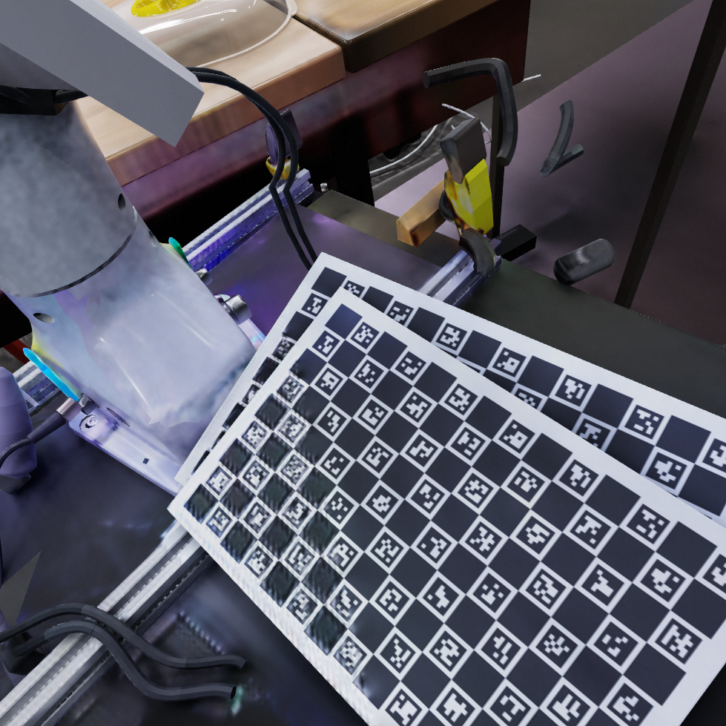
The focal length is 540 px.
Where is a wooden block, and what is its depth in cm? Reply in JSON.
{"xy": [429, 212], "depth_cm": 47.4}
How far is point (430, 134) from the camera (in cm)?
206.3
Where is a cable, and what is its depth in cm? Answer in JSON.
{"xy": [119, 651], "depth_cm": 33.6}
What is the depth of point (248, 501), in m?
0.359
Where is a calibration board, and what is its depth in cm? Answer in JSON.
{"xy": [393, 472], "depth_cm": 33.3}
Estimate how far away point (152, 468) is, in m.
0.423
